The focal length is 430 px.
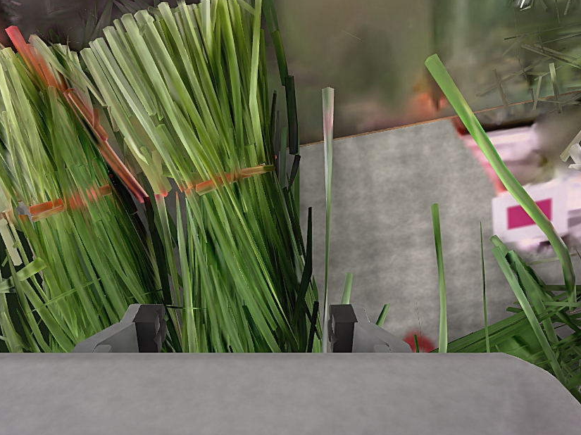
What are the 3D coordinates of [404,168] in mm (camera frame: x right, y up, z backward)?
(81, 35, -312)

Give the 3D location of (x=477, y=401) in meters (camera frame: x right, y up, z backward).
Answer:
(0.054, -0.054, -0.126)

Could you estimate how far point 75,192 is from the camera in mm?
270

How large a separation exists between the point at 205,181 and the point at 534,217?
211 mm

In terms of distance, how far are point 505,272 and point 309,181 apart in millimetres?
150

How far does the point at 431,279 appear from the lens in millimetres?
337

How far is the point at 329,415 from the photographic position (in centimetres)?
11.8

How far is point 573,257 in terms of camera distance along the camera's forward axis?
1.086 feet

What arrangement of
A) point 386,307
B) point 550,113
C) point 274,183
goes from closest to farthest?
point 386,307
point 274,183
point 550,113

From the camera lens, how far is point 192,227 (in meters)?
0.26

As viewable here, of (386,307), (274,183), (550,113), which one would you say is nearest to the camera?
(386,307)

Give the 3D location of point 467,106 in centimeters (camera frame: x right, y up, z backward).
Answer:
(10.3, 6.5, -26.0)

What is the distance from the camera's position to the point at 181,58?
0.24 metres

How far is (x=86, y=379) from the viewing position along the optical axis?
0.418ft

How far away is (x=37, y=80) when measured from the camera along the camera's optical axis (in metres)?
0.26

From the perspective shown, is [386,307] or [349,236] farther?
[349,236]

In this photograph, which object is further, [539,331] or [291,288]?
[539,331]

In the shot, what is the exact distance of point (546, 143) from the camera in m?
0.31

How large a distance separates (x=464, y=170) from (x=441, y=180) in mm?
17

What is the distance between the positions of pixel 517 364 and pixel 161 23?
0.23 meters

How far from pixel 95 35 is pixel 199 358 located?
244 mm

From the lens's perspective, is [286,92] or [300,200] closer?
[286,92]

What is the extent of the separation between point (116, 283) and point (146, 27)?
0.16 meters
